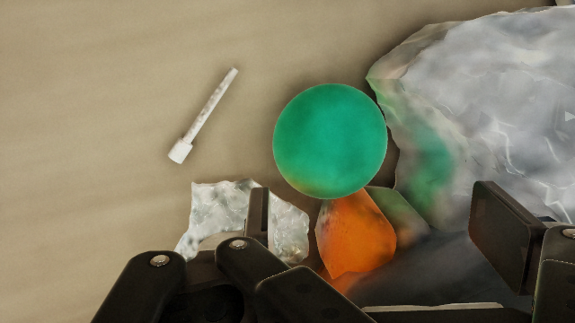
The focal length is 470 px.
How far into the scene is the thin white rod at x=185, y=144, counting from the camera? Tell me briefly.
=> Maybe 9.2 inches.
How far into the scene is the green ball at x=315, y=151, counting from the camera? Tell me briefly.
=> Maybe 8.6 inches.
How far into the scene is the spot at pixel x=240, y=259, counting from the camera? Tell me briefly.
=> Maybe 4.4 inches.
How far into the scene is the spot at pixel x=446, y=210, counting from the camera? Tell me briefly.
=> Maybe 9.7 inches.
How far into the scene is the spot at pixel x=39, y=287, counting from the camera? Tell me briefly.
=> Maybe 9.6 inches.
